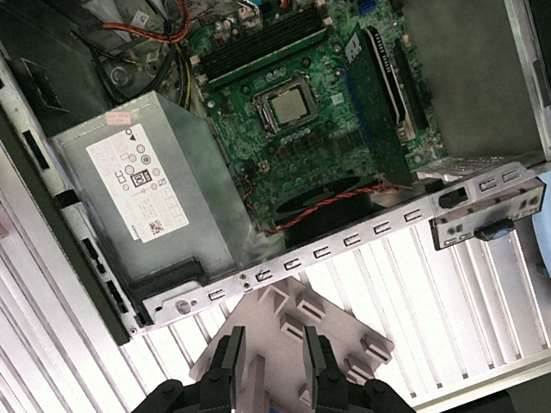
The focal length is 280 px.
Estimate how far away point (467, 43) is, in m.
0.246
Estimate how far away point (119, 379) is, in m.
0.405
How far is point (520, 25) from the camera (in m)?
0.176
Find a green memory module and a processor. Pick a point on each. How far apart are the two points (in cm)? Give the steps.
Green memory module: at (241, 70), depth ≈ 29.7 cm
Processor: at (287, 107), depth ≈ 31.8 cm
Gap across the image ≈ 6.1 cm
Depth gap = 31.8 - 29.7 = 2.1 cm
Total distance = sqrt(gap across the image^2 + depth gap^2) = sqrt(6.1^2 + 2.1^2) = 6.5 cm
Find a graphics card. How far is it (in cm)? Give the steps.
Location: (363, 57)
Edge pixels: (355, 26), (408, 185)
Size in the image = sqrt((408 - 355)^2 + (185 - 26)^2) = 168 px
Physical size ≈ 15.8 cm
Distance = focal length * physical size / size in the image = 280 * 15.8 / 168 = 26.3 cm
